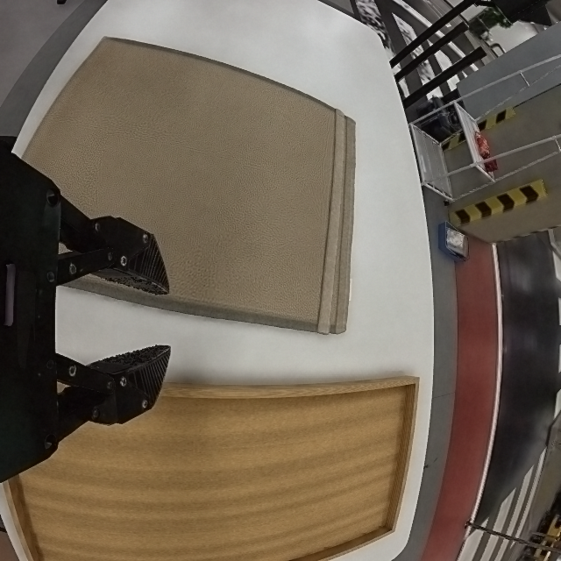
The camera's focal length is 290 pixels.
- forward distance from fingertips along the tool axis to the wooden tray wall at (186, 391) (cm): 4
- the spot at pixel (250, 167) forward distance from tips along the tool axis (cm): 10
- the spot at pixel (153, 45) left/right from fingers (cm; positive means right): -9
- TCP approach offset of the spot at pixel (153, 45) (cm): 3
- required lateral move for the spot at pixel (375, 301): right
- sideways offset of the spot at pixel (250, 167) from fingertips (cm; use signs: + is right): 4
